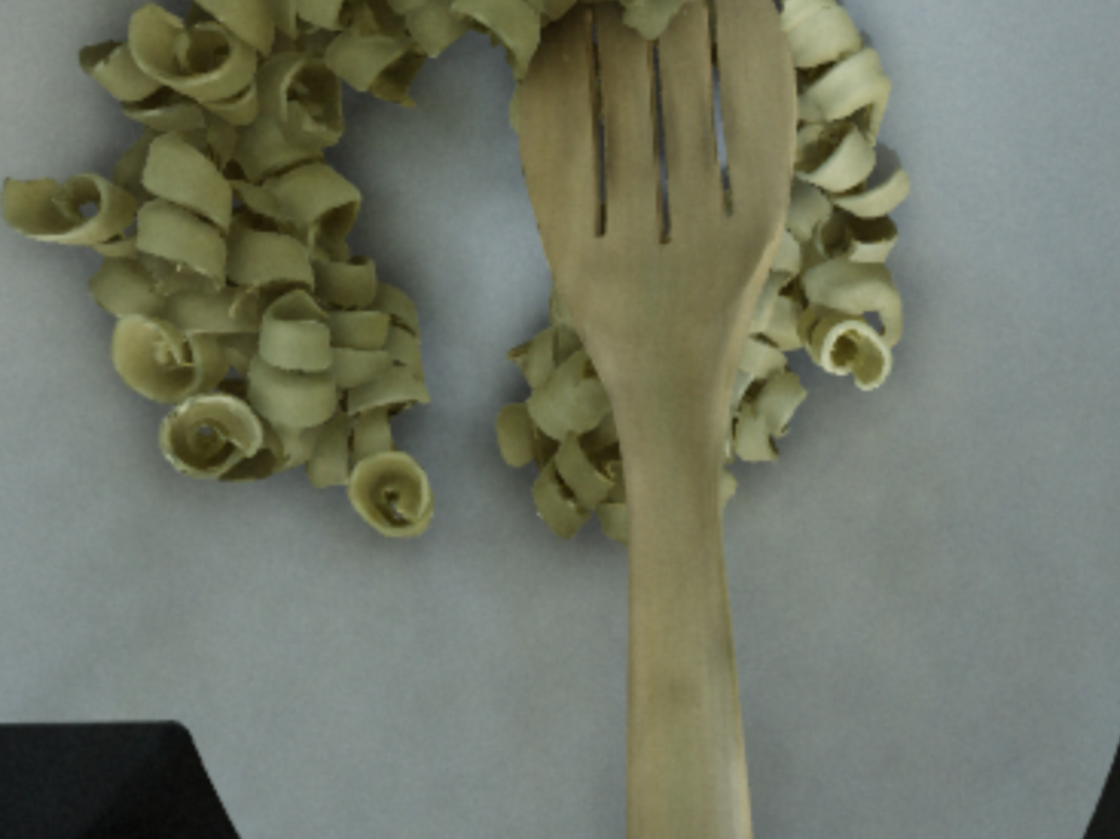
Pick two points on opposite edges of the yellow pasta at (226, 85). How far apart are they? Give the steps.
Actual span ~ 4.2 cm
Edges: (125, 114), (323, 58)
Span in pixels = sqrt((323 - 125)**2 + (114 - 58)**2) = 206 px
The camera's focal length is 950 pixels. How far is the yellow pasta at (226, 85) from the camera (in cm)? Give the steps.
Depth = focal length * actual span / span in pixels = 950 * 4.2 / 206 = 19.4 cm
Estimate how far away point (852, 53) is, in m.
0.199
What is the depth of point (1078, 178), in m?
0.168
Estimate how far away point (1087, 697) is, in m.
0.161
